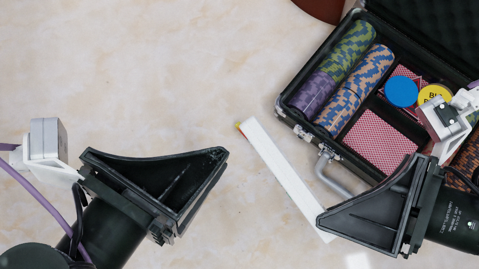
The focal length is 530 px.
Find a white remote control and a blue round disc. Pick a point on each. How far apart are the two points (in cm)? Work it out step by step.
White remote control: pixel (313, 203), depth ≈ 52.9 cm
Blue round disc: pixel (395, 88), depth ≈ 76.3 cm
Gap across the image ≈ 20.2 cm
Depth gap = 76.3 − 52.9 = 23.4 cm
Distance = √(gap across the image² + depth gap²) = √(20.2² + 23.4²) = 30.9 cm
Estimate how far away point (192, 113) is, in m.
0.760
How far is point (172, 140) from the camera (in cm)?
74.5
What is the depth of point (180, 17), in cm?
81.1
